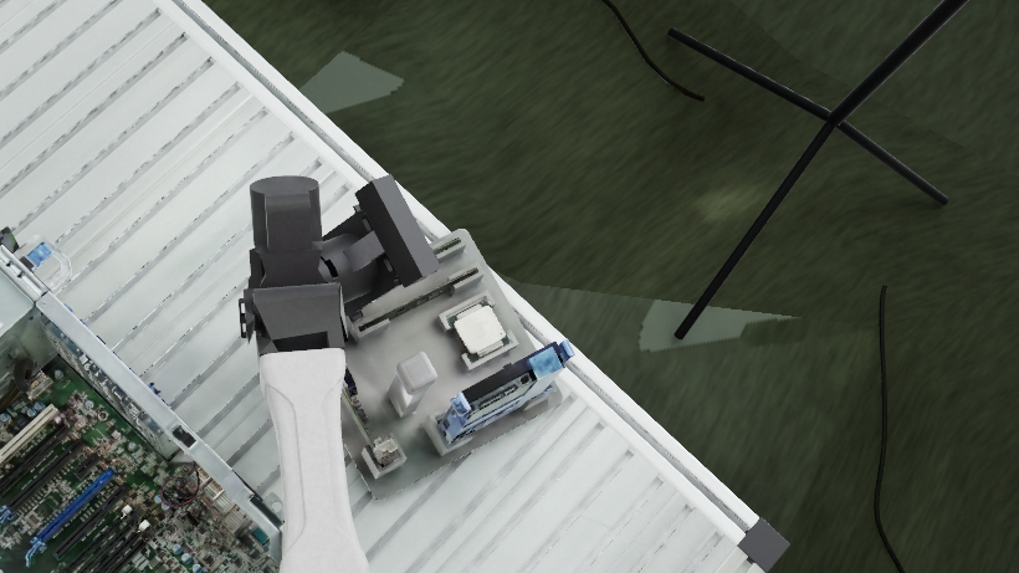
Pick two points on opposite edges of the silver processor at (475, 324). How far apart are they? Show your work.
Real size ≈ 5.2 cm
Edges: (466, 308), (491, 352)
Size in pixels = √((491 − 466)² + (352 − 308)²) = 51 px
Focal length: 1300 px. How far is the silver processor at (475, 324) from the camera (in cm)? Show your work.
Distance = focal length × real size ÷ size in pixels = 1300 × 5.2 ÷ 51 = 132.5 cm
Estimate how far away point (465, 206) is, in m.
2.269
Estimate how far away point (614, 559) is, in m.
1.290
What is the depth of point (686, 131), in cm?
236.1
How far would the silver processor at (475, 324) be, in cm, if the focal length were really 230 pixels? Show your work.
Distance = focal length × real size ÷ size in pixels = 230 × 5.2 ÷ 51 = 23.5 cm
